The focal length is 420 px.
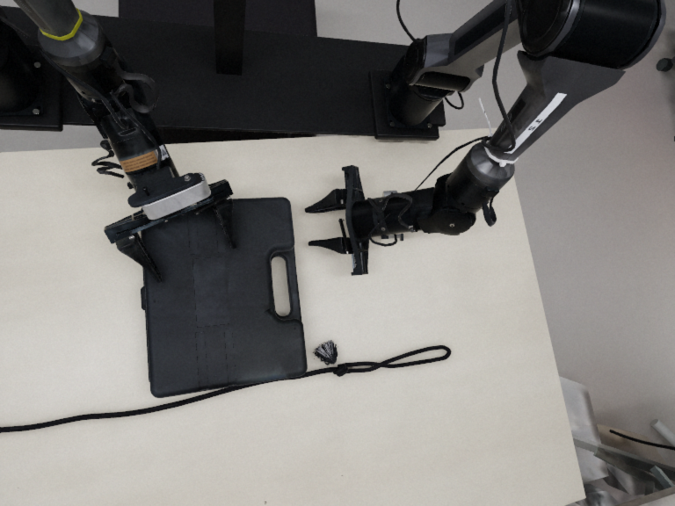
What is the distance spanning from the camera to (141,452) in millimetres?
592

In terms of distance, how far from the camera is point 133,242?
1.717ft

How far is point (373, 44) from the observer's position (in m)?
0.77

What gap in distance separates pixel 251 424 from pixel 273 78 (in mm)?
557

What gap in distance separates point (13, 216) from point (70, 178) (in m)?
0.09

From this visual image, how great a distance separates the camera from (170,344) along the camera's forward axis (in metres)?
0.57

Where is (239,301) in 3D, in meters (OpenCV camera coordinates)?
(-0.139, 0.069, 0.600)

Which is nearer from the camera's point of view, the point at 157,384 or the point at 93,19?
the point at 93,19

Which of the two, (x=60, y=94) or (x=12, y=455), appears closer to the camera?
(x=12, y=455)

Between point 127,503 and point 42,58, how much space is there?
639 millimetres

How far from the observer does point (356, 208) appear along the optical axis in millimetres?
612

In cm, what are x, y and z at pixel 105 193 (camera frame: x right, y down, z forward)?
(-34.7, -8.9, 63.2)

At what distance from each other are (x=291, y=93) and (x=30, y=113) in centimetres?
37.9

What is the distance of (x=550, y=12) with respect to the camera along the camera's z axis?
338 millimetres

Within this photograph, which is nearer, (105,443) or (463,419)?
(105,443)

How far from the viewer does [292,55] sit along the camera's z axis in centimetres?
72.6

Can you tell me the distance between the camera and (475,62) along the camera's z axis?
1.792 feet
